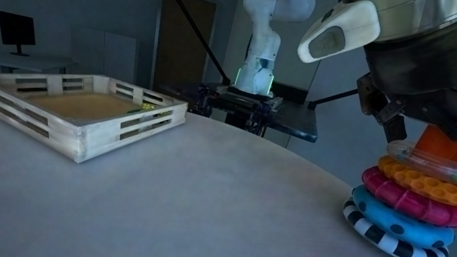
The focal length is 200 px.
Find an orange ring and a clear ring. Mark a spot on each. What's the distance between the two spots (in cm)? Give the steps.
Orange ring: pixel (436, 185), depth ≈ 20.1 cm
Clear ring: pixel (414, 162), depth ≈ 21.2 cm
Gap across the image ≈ 2.5 cm
Depth gap = 21.2 - 20.1 = 1.1 cm
Straight-line distance = sqrt(gap across the image^2 + depth gap^2) = sqrt(2.5^2 + 1.1^2) = 2.7 cm
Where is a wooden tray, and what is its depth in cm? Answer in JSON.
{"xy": [84, 138], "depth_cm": 26.5}
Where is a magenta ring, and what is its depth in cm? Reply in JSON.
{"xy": [440, 219], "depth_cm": 20.2}
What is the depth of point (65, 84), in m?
0.501
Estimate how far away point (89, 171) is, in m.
0.259
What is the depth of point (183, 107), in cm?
48.4
